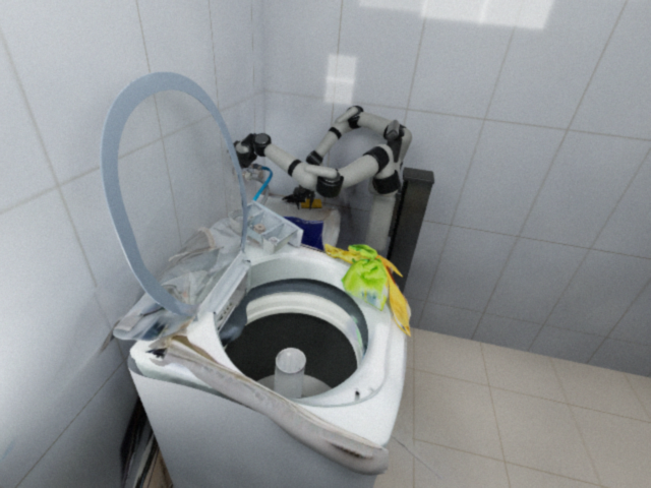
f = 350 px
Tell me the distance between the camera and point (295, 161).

1.17 m.

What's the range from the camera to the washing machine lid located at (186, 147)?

0.89 m.

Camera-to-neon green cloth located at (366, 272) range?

1.18 m.

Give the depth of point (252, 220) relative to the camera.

1.26 m.

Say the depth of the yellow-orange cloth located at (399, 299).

1.18 m.

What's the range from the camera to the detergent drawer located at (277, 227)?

1.23 m.

